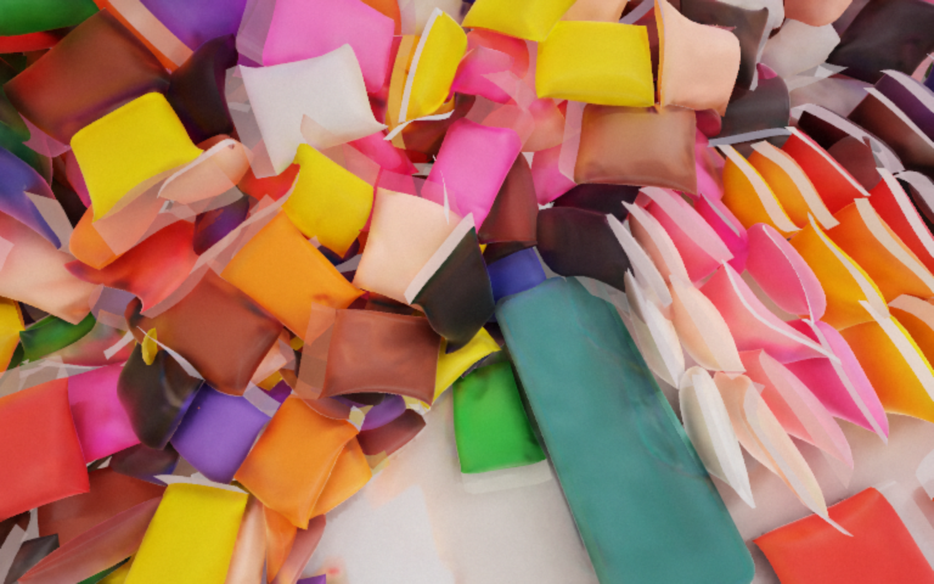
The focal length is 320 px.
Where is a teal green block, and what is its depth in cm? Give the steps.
Pixel: (658, 526)
Opposite edges: (556, 475), (676, 415)
Apparent size = sqrt((676 - 556)^2 + (475 - 415)^2) = 134 px
Physical size ≈ 6.7 cm
Distance = focal length * physical size / apparent size = 320 * 6.7 / 134 = 16.0 cm
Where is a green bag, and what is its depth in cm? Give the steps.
Pixel: (489, 444)
Opposite edges: (455, 439), (528, 420)
Apparent size = sqrt((528 - 455)^2 + (439 - 420)^2) = 75 px
Physical size ≈ 4.6 cm
Distance = focal length * physical size / apparent size = 320 * 4.6 / 75 = 19.6 cm
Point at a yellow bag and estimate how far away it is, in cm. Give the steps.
Pixel: (197, 543)
Opposite edges: (148, 526), (233, 549)
Apparent size = sqrt((233 - 148)^2 + (549 - 526)^2) = 88 px
Physical size ≈ 4.8 cm
Distance = focal length * physical size / apparent size = 320 * 4.8 / 88 = 17.5 cm
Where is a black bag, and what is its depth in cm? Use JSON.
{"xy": [153, 420], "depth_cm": 16.4}
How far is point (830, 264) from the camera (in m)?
0.150
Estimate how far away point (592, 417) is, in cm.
16.5
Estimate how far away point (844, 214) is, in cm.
15.9
